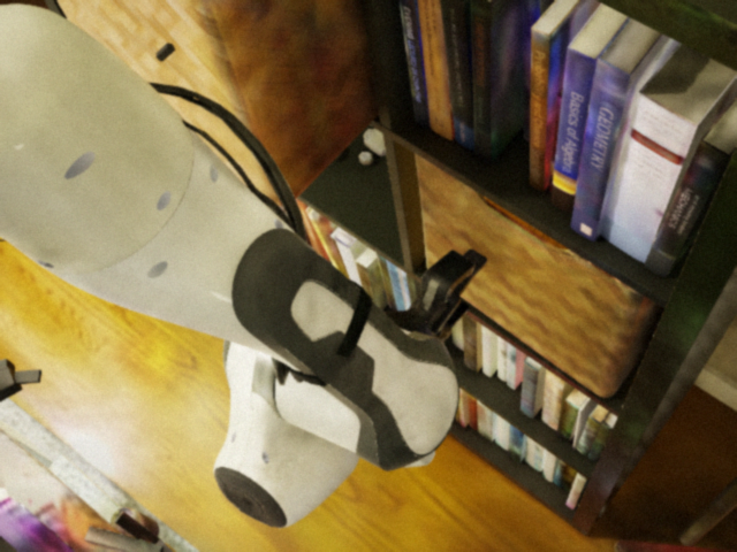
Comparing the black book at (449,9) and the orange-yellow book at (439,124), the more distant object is the orange-yellow book.
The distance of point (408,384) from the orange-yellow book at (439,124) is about 42.2 cm.
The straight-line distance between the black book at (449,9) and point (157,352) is 149.2 cm.
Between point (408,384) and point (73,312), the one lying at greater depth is point (73,312).
